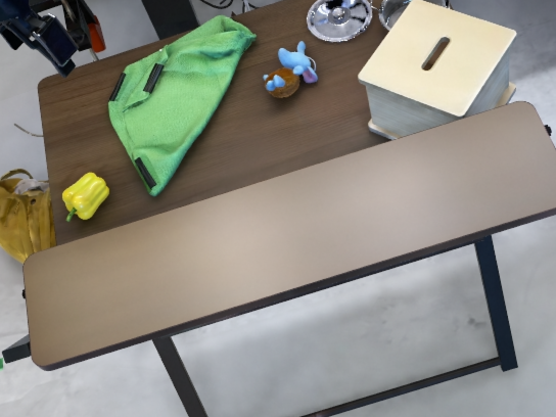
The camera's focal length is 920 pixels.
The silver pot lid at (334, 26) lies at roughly one hundred thirty-five centimetres from the camera.
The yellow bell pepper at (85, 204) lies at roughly one hundred twenty-three centimetres from the camera.
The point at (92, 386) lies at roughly one hundred ninety-two centimetres from the camera.
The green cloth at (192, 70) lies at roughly one hundred thirty-five centimetres from the camera.
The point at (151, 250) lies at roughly one hundred seven centimetres from the camera.
